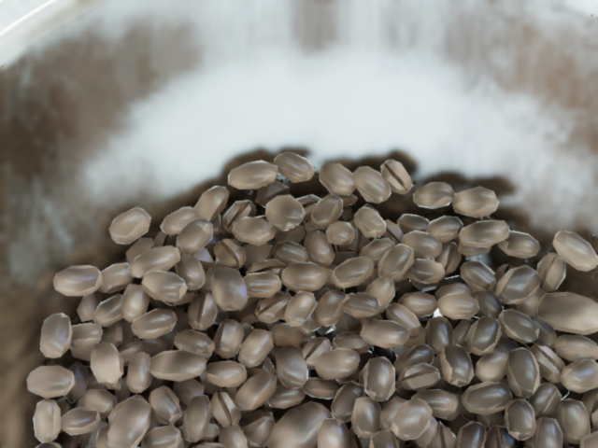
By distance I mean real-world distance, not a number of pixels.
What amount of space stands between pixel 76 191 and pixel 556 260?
4.52 inches

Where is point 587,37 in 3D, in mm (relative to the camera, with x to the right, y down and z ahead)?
(61, -39, 187)

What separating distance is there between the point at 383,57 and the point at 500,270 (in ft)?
0.199

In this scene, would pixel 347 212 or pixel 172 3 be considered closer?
pixel 172 3

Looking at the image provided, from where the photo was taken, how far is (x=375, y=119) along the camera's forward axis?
0.222m

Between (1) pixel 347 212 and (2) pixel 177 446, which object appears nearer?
(2) pixel 177 446

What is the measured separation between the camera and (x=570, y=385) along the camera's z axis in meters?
0.201

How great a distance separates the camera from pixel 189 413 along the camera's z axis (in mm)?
203

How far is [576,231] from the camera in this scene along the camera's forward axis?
0.209 m

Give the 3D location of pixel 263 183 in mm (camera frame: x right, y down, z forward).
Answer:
(-9, -10, 221)

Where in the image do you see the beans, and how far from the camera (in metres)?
[262, 431], 0.208 metres

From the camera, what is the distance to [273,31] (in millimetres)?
207

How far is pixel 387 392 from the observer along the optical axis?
199mm

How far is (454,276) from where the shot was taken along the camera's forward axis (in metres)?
0.226

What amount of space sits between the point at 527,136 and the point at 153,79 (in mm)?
88

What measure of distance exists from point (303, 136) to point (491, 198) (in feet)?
0.163

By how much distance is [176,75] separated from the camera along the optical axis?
0.208 meters

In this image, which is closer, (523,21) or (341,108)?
(523,21)
